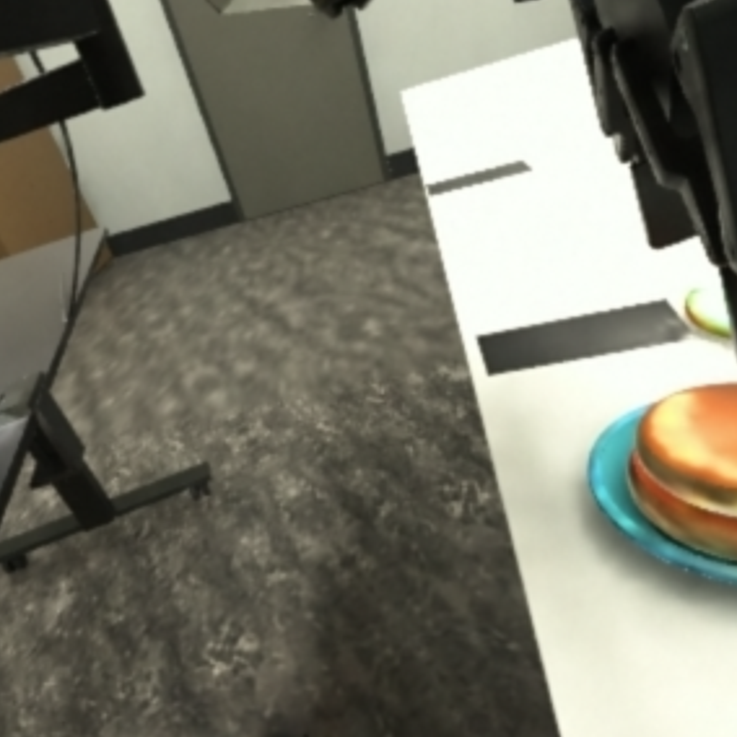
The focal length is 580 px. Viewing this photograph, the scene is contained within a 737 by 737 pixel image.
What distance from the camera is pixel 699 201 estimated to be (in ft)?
0.516

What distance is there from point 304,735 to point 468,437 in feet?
2.623

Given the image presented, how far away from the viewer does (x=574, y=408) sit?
295mm

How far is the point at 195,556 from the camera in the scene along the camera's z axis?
1.362m

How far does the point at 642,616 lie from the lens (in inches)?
7.83

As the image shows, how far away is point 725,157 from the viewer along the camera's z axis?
0.127m

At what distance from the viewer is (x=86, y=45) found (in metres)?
0.282

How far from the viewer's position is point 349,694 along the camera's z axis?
1005 mm

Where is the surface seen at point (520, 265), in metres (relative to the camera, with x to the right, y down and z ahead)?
(0.104, -0.072, 0.444)

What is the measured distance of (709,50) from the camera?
0.119 metres

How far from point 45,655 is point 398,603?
31.28 inches

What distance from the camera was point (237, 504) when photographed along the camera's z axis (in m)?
1.490

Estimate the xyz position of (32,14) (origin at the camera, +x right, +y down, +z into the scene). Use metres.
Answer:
(-0.146, -0.150, 0.239)

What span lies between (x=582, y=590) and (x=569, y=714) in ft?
0.146

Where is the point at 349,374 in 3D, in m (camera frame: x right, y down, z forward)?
(-0.092, 0.033, 1.916)
